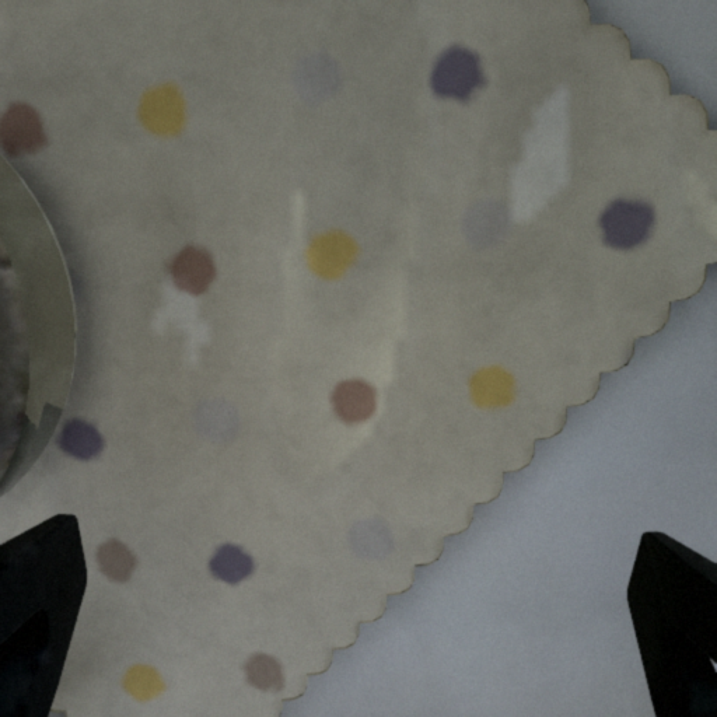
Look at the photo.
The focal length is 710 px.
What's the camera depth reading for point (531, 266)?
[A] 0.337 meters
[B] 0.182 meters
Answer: B
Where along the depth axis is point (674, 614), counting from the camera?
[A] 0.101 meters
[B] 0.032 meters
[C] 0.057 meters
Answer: A
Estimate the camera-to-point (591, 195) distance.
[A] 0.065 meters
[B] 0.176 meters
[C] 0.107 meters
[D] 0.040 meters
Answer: B
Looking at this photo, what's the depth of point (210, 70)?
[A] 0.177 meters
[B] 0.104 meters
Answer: A
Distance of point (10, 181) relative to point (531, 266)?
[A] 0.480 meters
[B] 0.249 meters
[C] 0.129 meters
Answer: C
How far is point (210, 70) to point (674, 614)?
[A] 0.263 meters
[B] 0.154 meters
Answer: B
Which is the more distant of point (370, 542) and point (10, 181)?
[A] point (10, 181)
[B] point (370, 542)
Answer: B
